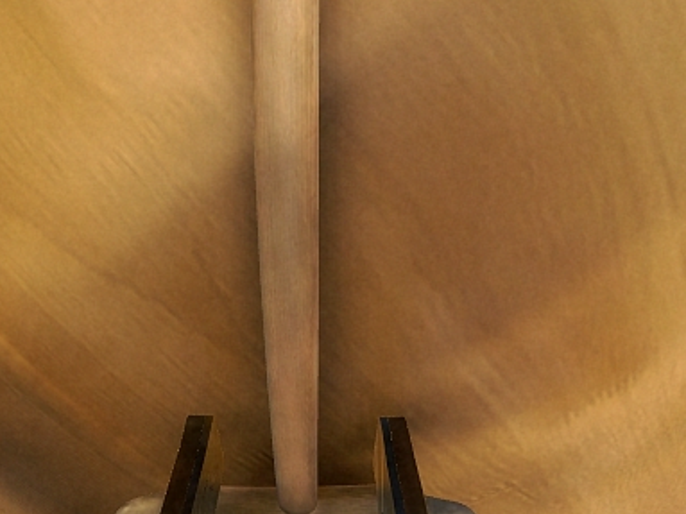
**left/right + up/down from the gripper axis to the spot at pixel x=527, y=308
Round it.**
6 cm right and 4 cm up to line up with the spot at pixel x=527, y=308.

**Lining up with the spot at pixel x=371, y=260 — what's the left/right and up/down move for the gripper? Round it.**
2 cm right and 5 cm up, roughly.

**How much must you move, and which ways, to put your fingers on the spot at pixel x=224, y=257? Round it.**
Move 2 cm left, 5 cm up and 1 cm forward.

